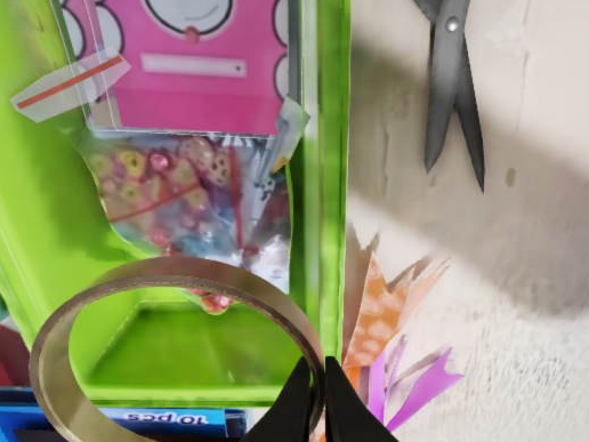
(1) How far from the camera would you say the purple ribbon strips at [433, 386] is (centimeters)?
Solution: 21
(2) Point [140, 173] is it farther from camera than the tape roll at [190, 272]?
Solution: yep
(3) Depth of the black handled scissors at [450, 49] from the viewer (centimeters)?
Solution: 16
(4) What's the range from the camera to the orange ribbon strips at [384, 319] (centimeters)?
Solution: 18
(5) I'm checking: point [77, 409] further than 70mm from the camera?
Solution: yep
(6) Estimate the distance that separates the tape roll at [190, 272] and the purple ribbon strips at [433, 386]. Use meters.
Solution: 0.20
